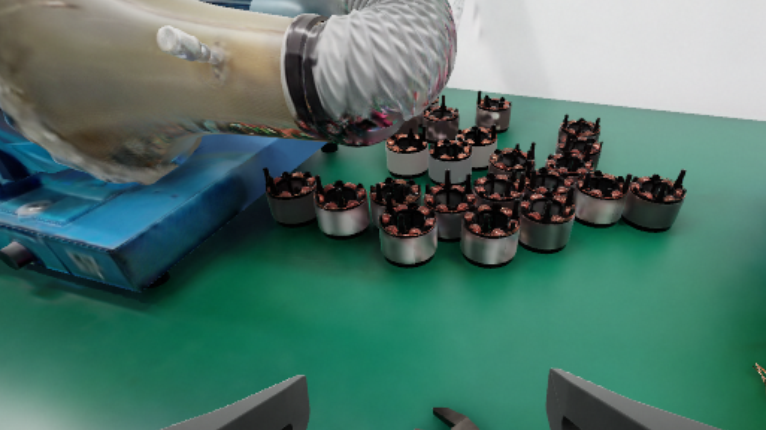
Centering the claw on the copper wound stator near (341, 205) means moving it 0.078 meters to the left and 0.010 meters up.
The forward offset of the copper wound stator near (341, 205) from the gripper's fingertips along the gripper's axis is 0.253 meters.
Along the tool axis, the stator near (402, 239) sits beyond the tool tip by 0.215 meters.
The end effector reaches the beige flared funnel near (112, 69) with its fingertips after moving 0.205 meters to the left, 0.110 meters up and 0.189 meters forward.
